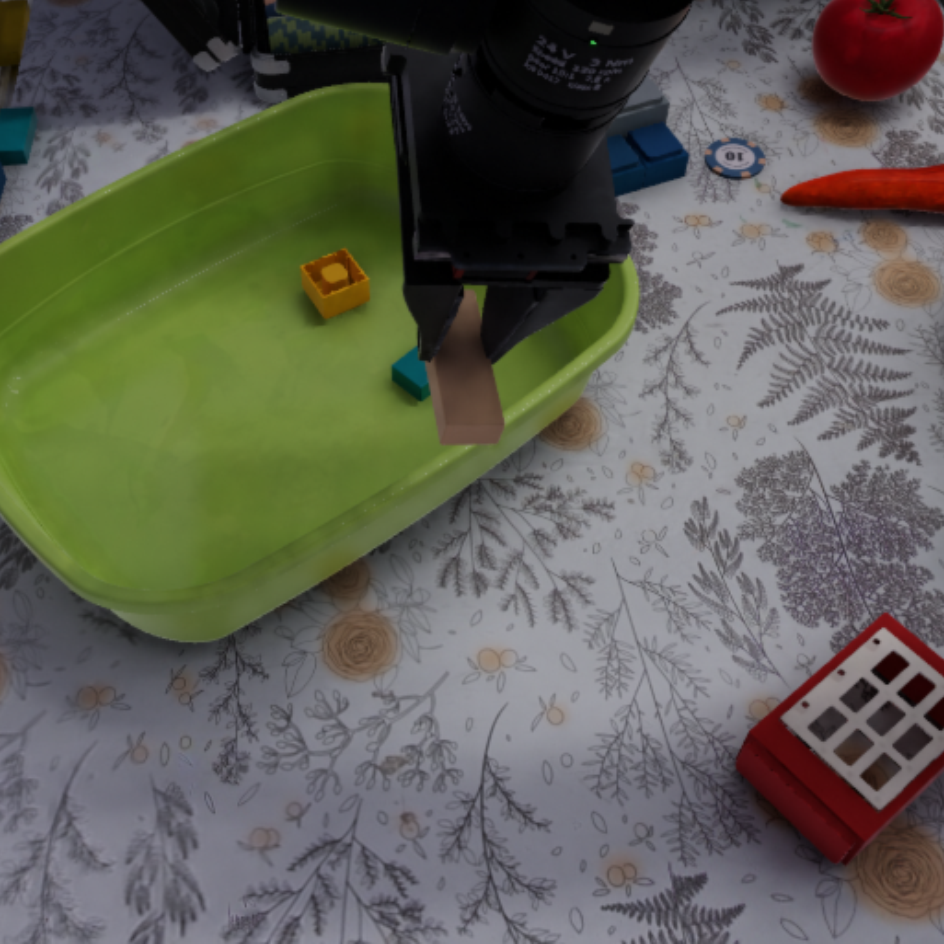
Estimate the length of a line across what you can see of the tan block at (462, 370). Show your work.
True size ≈ 2.8 cm
Opposite edges: (427, 378), (490, 364)
Size in the image = √((490 - 427)² + (378 - 364)²) = 65 px
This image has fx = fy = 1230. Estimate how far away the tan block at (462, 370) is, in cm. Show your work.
Distance from the camera = focal length × true size / size in the image = 1230 × 2.8 / 65 = 53.0 cm
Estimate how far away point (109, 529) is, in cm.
67.6
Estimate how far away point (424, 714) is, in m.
0.602
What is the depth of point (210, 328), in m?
0.762
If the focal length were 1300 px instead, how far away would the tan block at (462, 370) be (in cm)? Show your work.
Distance from the camera = focal length × true size / size in the image = 1300 × 2.8 / 65 = 56.0 cm
